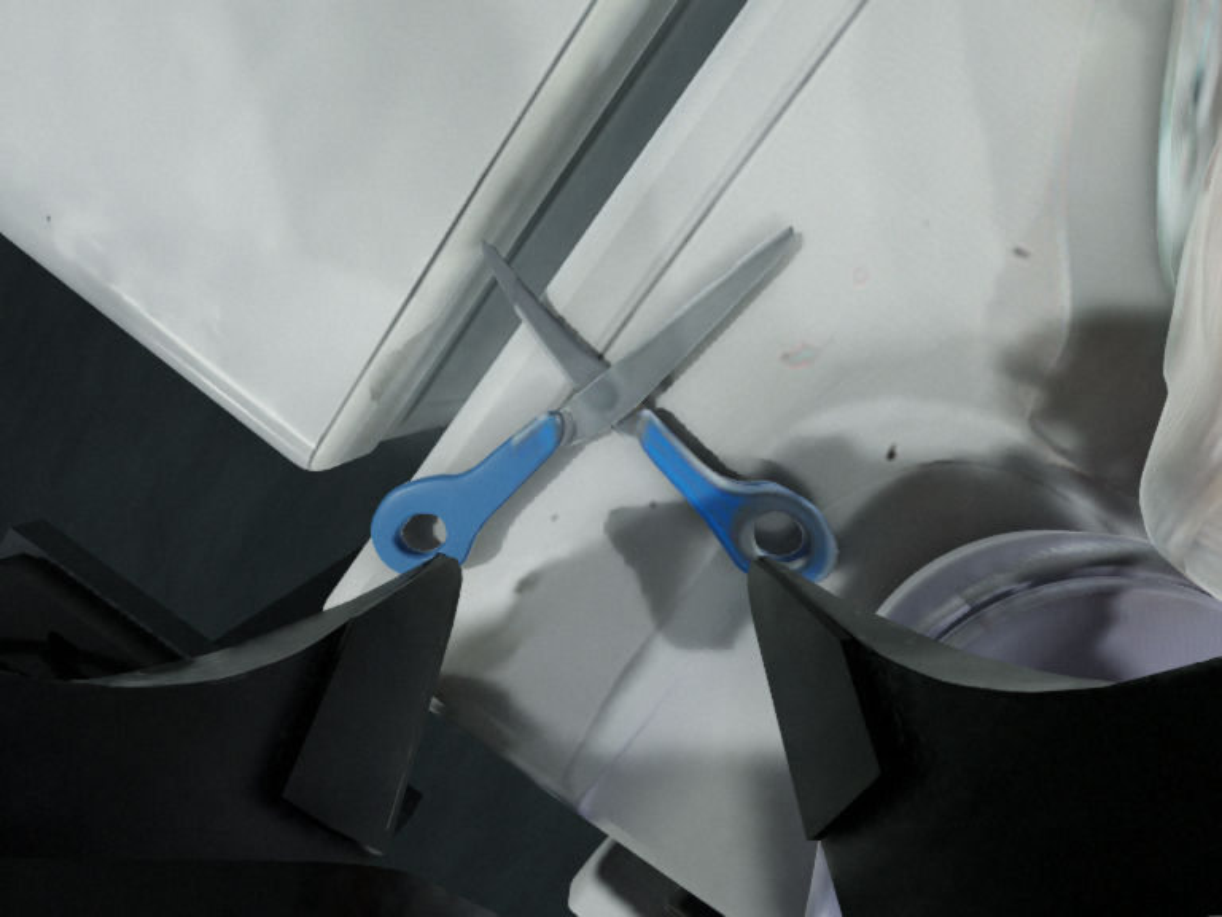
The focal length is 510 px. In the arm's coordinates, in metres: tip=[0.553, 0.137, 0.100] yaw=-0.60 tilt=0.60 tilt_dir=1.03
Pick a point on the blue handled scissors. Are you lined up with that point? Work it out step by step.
Blue handled scissors: pixel (677, 335)
Spot straight below the gripper: (612, 494)
Error right in the image ≈ 0.025 m
Error up in the image ≈ 0.063 m
Image right, in the arm's axes = (cos(yaw), sin(yaw)) = (cos(-0.60), sin(-0.60)) = (0.825, -0.565)
Image up, in the arm's axes = (-sin(yaw), cos(yaw)) = (0.565, 0.825)
Move = error right × image right + error up × image up = 0.025 × (0.825, -0.565) + 0.063 × (0.565, 0.825) = (0.056, 0.038) m
Goal = tip + move = (0.553, 0.137) + (0.056, 0.038) = (0.609, 0.175) m
Distance to move = √(0.056² + 0.038²) = 0.068 m
Lined up (within 0.02 m)? 0.068 ≥ 0.02, so no
